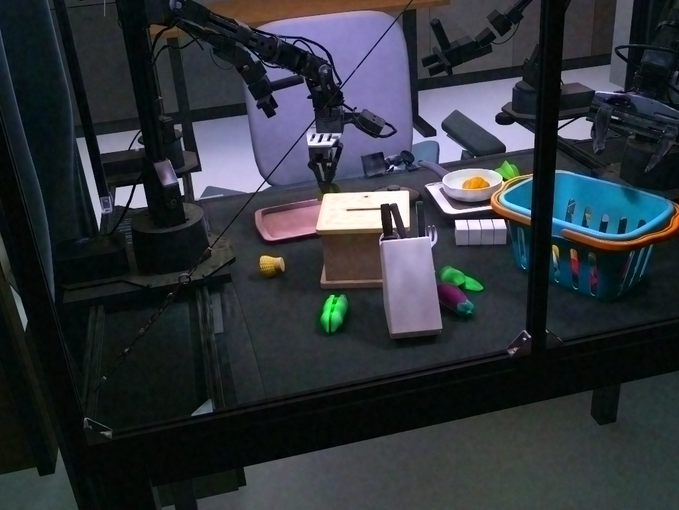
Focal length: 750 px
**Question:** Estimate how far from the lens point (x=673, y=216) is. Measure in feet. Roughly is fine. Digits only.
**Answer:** 4

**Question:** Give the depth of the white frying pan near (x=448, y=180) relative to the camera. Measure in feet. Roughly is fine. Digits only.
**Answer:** 5

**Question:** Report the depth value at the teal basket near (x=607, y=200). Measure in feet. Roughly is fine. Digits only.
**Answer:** 4

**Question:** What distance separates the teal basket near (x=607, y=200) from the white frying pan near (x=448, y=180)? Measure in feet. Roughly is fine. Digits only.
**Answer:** 1

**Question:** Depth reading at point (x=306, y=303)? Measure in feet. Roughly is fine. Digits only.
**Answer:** 4

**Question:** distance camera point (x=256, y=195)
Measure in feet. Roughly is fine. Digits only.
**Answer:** 5

